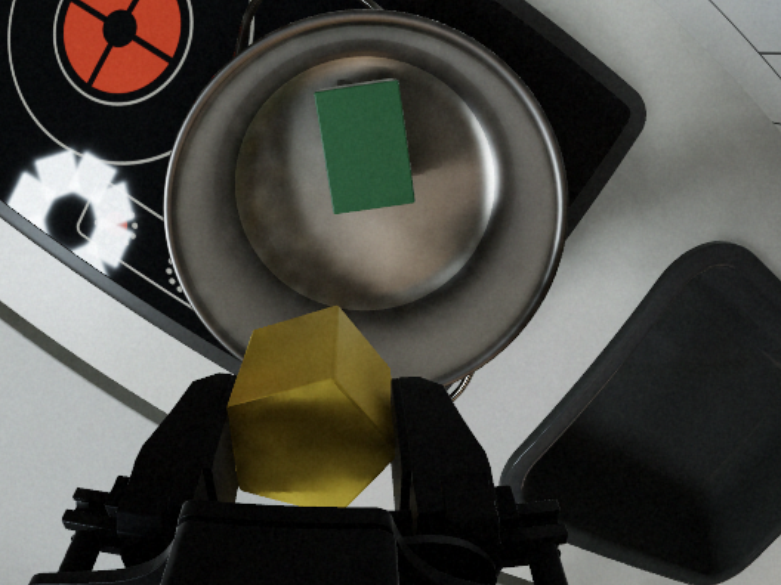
> Would the hand remain short of the green block at pixel (352, 164) following a 3 inches forward move along its axis?
nope
> According to the camera on the gripper, do we move up or down to point at the green block at pixel (352, 164)?
up
> Exercise: find the lateral displacement from the fingertips to the green block at pixel (352, 164).
right: 0.3 inches
